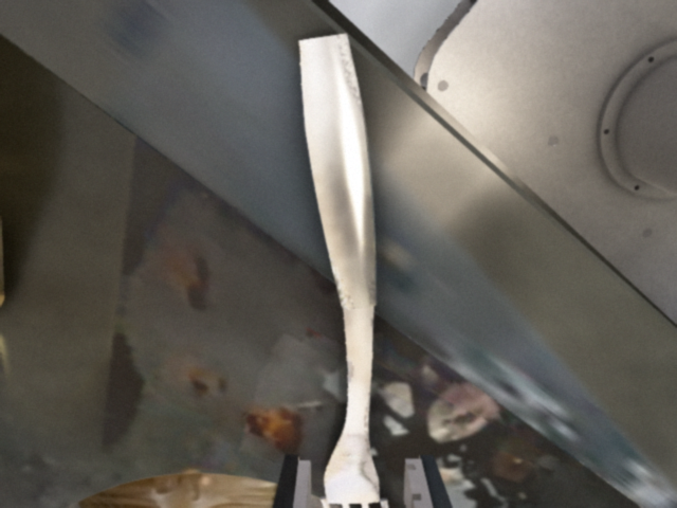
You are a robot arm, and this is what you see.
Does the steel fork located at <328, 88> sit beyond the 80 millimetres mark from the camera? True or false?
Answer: true
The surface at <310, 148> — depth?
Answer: That's 119 millimetres.
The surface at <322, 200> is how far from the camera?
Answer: About 124 millimetres.
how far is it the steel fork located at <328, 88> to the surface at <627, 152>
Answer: 597 millimetres or so.
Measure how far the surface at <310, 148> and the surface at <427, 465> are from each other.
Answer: Roughly 83 millimetres in a straight line.
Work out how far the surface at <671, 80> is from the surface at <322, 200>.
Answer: approx 571 millimetres
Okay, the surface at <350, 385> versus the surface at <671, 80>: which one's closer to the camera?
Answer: It's the surface at <350, 385>.
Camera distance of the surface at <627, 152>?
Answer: The surface at <627, 152> sits about 589 millimetres away.
